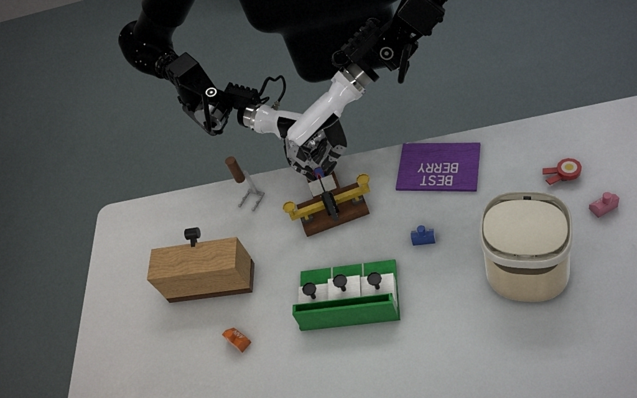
Measured from the camera, the farther of the board and the cream container at x=517, y=263 is the board.
The width of the board is 151 mm.
Along the camera's viewing axis, the box at x=173, y=272 is 1144 mm out.
A straight line from the box at x=173, y=272 to the orange name block at x=243, y=341 would be 172 mm long.
The breadth of the cream container at x=517, y=263 is about 127 mm.
